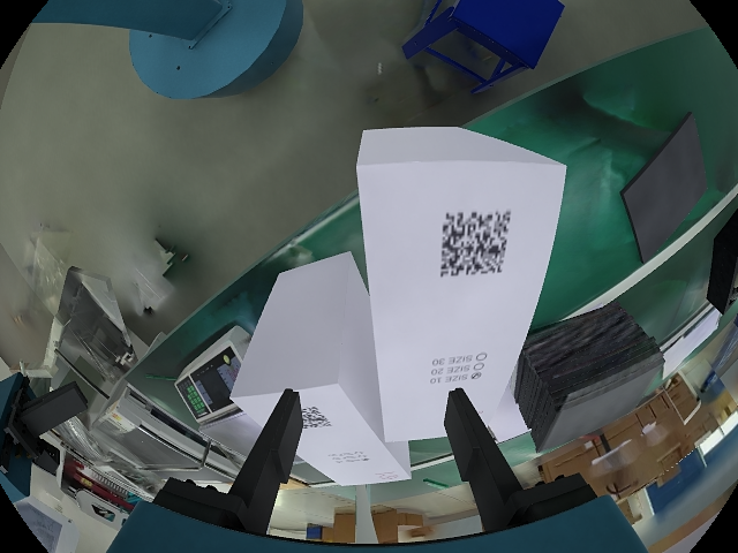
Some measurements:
Q1. How far apart are the blue stool located at (526,22) and the white box located at (426,244) in real space, point to point (inches)? Number only.
A1. 27.4

Q2. How far is point (362,123) from point (268,350) (inches)? Number only.
A2. 36.5

Q3. Could you estimate how far the white box located at (426,244) is from the camera (inches)? Number only.
A3. 5.9

Q4. How far off is point (491,257) from point (225,380) (inches)? Number only.
A4. 18.9

Q5. In the actual world, point (221,403) is how far from point (212,179) (inches)? Number only.
A5. 37.1

Q6. Does point (491,257) sit beyond the 3.8 inches mark from the camera? Yes or no?
A6. Yes

